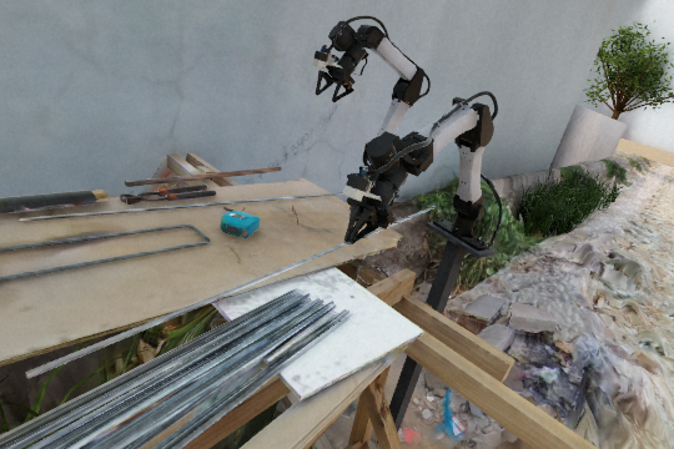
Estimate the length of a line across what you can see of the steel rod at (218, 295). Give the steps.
Real size ≈ 50.7 cm
Endpoints: (26, 375), (349, 241)
Size in the image = √((349 - 26)² + (375 - 241)²) = 350 px
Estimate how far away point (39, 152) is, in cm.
126.0
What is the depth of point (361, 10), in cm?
207.0
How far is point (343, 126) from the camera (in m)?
2.339
